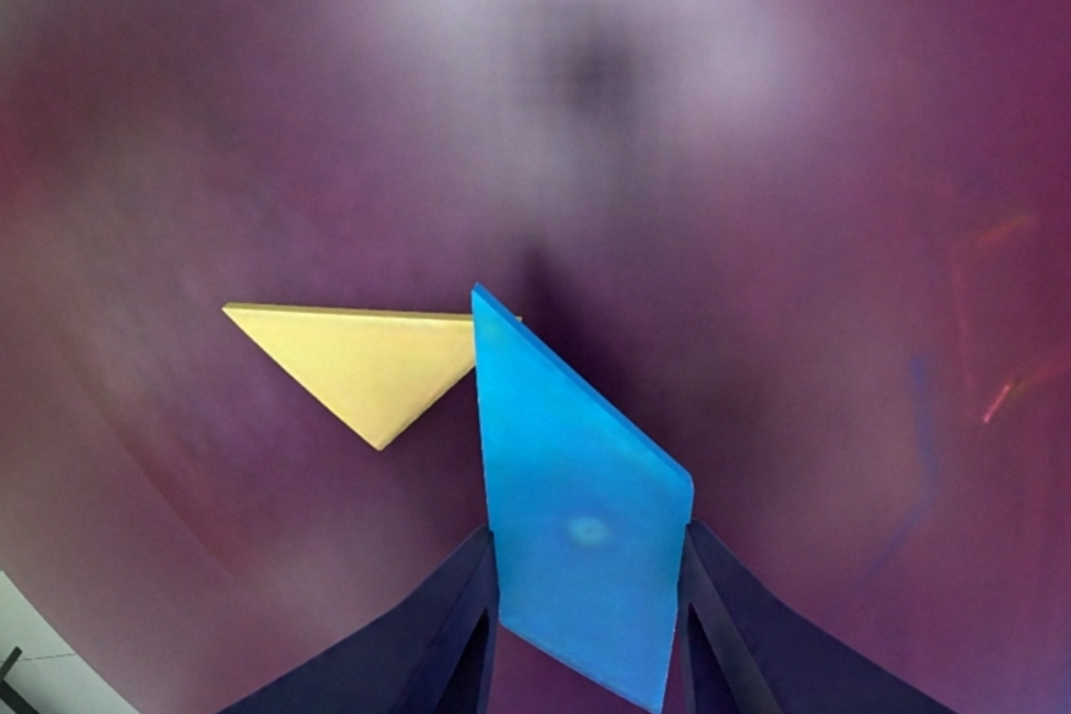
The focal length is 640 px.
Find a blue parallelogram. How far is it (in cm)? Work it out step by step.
Position in the image: (549, 449)
Endpoints: (487, 505), (693, 489)
Size in the image = √((693 - 487)² + (505 - 489)²) = 207 px
True size ≈ 3.3 cm
Distance from the camera = focal length × true size / size in the image = 640 × 3.3 / 207 = 10.2 cm
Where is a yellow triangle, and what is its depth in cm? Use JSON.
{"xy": [397, 352], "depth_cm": 12.9}
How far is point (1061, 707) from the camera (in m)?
0.205
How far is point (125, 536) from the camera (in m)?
0.158
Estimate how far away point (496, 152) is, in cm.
11.8
